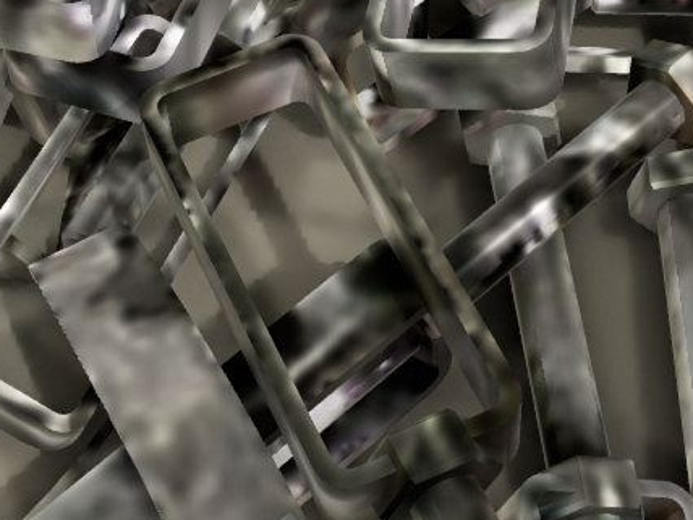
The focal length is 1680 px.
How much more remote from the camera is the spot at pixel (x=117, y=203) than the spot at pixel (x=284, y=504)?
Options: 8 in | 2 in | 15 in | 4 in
2 in

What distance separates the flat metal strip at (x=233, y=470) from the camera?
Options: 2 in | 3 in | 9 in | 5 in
9 in

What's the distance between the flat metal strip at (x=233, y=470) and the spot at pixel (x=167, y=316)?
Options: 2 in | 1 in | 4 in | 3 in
1 in

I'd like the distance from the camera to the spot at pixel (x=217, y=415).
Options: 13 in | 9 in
9 in

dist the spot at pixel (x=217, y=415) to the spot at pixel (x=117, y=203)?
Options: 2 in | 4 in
2 in

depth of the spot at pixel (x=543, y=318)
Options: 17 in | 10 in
10 in

